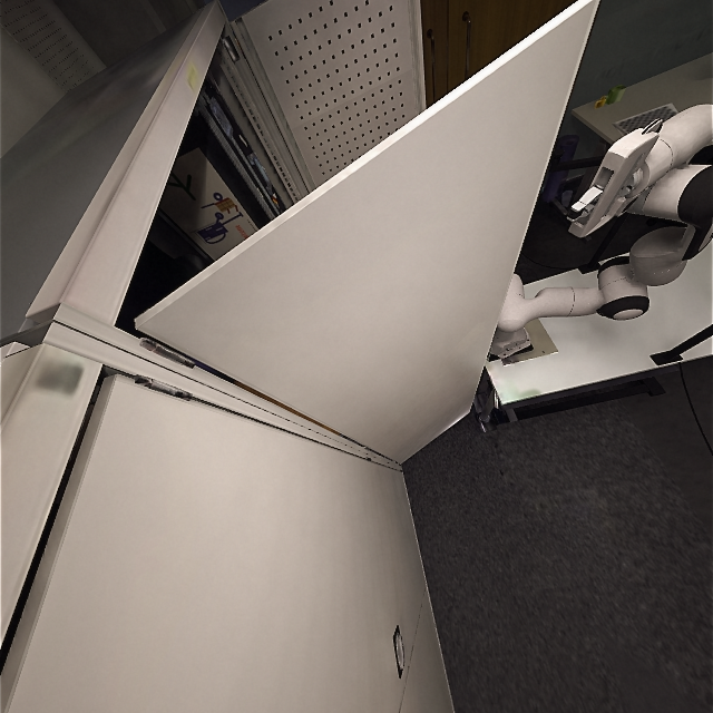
<question>Find out if the point at [132, 570] is farther than 0.14 m from the camera
Reply YES or NO.</question>
<answer>YES</answer>
<question>Find out if the point at [328, 666] is farther than 0.19 m from the camera
Reply YES or NO.</question>
<answer>YES</answer>
<question>Find out if the point at [383, 487] is farther than 1.8 m from the camera
Reply YES or NO.</question>
<answer>NO</answer>
<question>Find out if the point at [545, 309] is farther than 0.4 m from the camera
Reply YES or NO.</question>
<answer>YES</answer>
